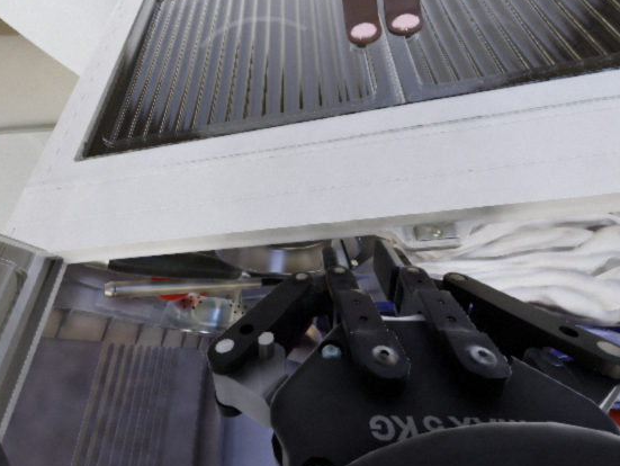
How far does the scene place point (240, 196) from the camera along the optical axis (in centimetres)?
12.5

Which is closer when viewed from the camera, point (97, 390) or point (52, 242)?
point (52, 242)

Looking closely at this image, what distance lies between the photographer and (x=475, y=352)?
0.232ft

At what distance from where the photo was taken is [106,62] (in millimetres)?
201

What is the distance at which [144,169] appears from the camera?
14.2cm

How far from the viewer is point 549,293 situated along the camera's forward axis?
162 millimetres

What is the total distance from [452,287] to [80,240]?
179 mm

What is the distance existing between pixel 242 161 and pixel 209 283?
112mm

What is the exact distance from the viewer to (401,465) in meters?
0.037

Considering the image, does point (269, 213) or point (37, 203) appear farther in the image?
point (37, 203)

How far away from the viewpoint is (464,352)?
7.3 centimetres

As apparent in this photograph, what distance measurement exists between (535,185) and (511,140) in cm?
2.4

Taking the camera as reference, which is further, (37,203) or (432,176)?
(37,203)

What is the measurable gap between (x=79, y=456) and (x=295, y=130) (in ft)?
0.859

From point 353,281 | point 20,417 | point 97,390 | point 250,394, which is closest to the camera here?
point 250,394

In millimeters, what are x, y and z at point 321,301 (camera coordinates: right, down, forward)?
(4, 31, 120)

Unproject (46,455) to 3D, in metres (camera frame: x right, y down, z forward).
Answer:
(-0.164, 0.137, 0.150)

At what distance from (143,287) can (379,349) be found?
6.53 inches

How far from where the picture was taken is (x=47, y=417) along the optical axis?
0.153 m

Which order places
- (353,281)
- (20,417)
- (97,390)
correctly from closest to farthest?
(353,281)
(20,417)
(97,390)

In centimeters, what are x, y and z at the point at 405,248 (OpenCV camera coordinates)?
(4.1, 0.7, 11.8)

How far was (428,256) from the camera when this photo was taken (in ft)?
0.611
